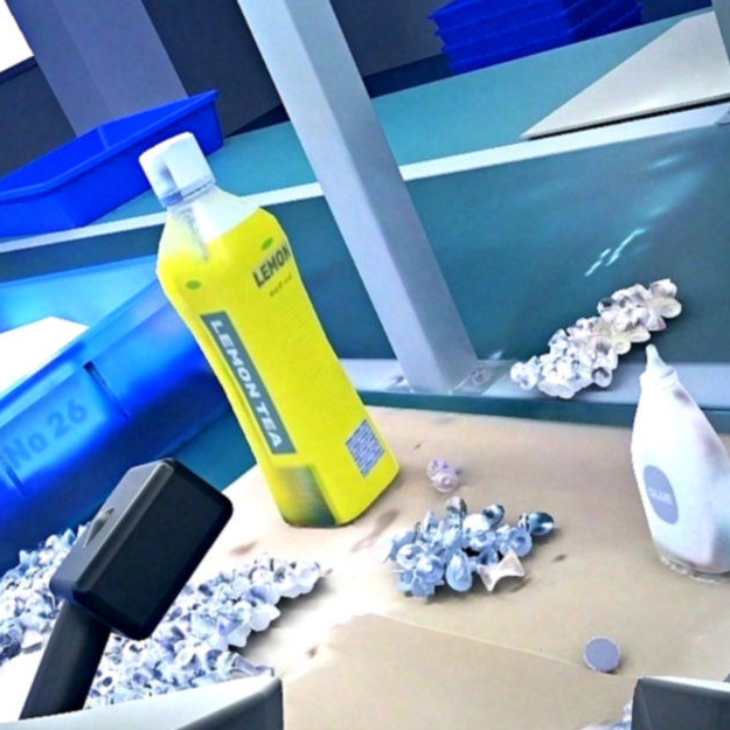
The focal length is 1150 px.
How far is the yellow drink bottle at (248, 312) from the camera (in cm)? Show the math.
Real size ~ 19.8 cm
Endpoints: (191, 197), (352, 518)
Size in the image = sqrt((352 - 191)**2 + (518 - 197)**2) = 359 px
Distance = focal length * real size / size in the image = 1150 * 19.8 / 359 = 63.4 cm
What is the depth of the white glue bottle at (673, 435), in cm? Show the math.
Real size ~ 9.8 cm
Endpoints: (649, 344), (711, 573)
Size in the image = sqrt((711 - 649)**2 + (573 - 344)**2) = 237 px
Distance = focal length * real size / size in the image = 1150 * 9.8 / 237 = 47.6 cm
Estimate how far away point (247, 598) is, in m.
0.596
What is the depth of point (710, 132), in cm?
102.5
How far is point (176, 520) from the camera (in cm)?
27.8
